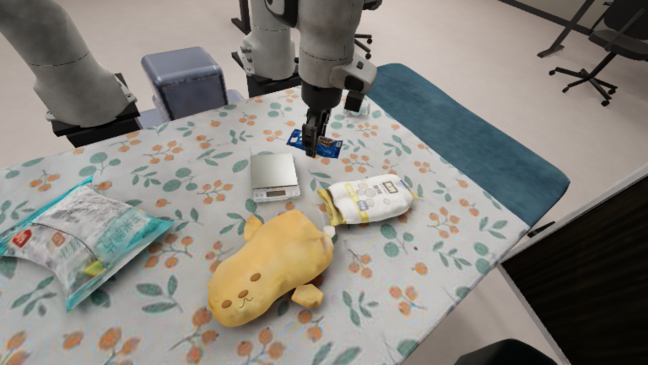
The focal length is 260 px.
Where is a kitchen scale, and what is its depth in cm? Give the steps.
Pixel: (277, 185)
Opposite edges: (251, 179), (296, 174)
Size in the image = sqrt((296 - 251)^2 + (179 - 174)^2) = 45 px
True size ≈ 9.8 cm
Distance = focal length * true size / size in the image = 260 * 9.8 / 45 = 56.6 cm
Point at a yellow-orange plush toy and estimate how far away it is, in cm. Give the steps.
Pixel: (257, 284)
Opposite edges: (213, 274), (331, 259)
Size in the image = sqrt((331 - 213)^2 + (274 - 259)^2) = 119 px
True size ≈ 18.4 cm
Distance = focal length * true size / size in the image = 260 * 18.4 / 119 = 40.2 cm
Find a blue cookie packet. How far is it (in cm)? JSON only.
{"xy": [334, 147], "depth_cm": 56.6}
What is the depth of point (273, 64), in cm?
79.5
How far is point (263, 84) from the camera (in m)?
0.815
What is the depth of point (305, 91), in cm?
44.7
